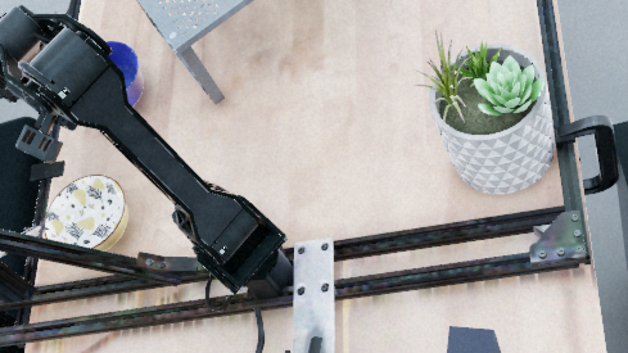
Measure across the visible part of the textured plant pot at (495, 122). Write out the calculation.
Actual size ≈ 17.6 cm
Edge pixels: (465, 51), (531, 184)
Size in the image = √((531 − 465)² + (184 − 51)²) = 148 px
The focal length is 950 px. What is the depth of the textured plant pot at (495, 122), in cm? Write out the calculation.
Distance from the camera = focal length × actual size ÷ size in the image = 950 × 17.6 ÷ 148 = 113.0 cm
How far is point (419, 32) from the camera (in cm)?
129.8
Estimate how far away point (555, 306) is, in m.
1.059
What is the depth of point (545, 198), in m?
1.122
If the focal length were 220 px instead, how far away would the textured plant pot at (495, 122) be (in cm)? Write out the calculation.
Distance from the camera = focal length × actual size ÷ size in the image = 220 × 17.6 ÷ 148 = 26.2 cm
